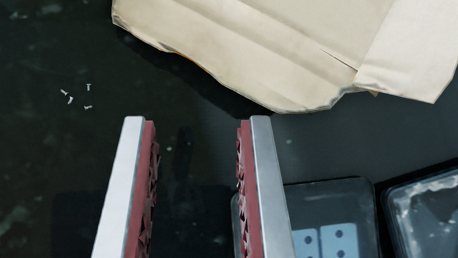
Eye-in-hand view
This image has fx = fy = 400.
(1) Which direction, left or right, aligns the end effector with point (x=279, y=136)?
Solution: Right
(2) What is the remaining forward travel for the fingers to reach point (x=59, y=61)? A rough figure will do. Say it as you would aloud.
Solution: Seven centimetres
(3) Along the direction of approach, how far does point (x=80, y=73) lie ahead of the tips? A rough figure will do. Say it as you would aloud.
Solution: Seven centimetres
(4) Should the TCP slide left or right to align with point (x=59, y=61)?
Solution: Left
(5) Find the left/right offset of point (x=80, y=73) relative to the tips of the gripper. A rough figure will do. Say it as you would aloud.
Solution: Left: six centimetres
(6) Estimate how far from the lens point (x=279, y=136) is. A rough figure will do. Say it as you would aloud.
Solution: Twenty centimetres
